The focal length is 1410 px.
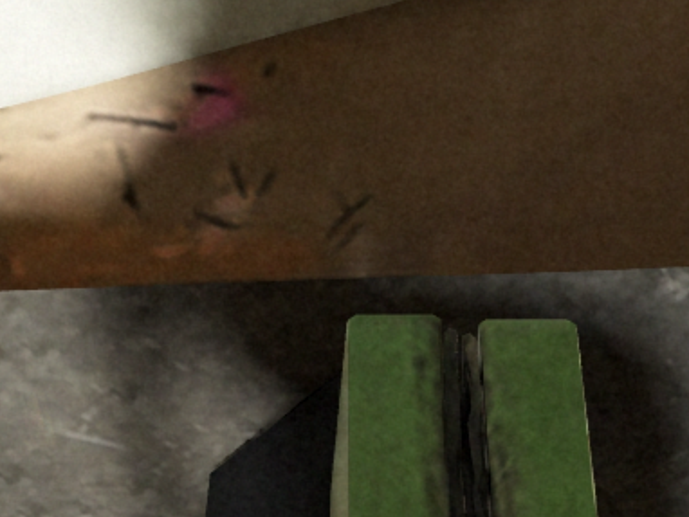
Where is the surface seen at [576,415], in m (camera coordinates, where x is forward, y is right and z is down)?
(0.102, 0.017, 0.011)

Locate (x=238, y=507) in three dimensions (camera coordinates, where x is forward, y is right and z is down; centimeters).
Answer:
(94.3, -7.0, 16.5)

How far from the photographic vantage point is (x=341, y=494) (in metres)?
0.10

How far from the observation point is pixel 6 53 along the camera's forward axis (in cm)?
24.9

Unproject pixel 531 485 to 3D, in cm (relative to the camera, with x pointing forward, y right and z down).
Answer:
(9.7, 1.3, 1.6)

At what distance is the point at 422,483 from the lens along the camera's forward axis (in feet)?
0.32

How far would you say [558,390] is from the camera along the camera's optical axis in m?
0.10

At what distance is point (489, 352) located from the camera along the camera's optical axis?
0.348ft

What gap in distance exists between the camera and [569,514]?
0.10m

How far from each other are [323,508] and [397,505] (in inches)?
30.57

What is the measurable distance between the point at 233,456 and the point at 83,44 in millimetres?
760

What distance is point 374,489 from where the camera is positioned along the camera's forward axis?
9.7cm

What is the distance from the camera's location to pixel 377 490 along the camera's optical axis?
97 mm

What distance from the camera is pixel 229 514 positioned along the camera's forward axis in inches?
37.30
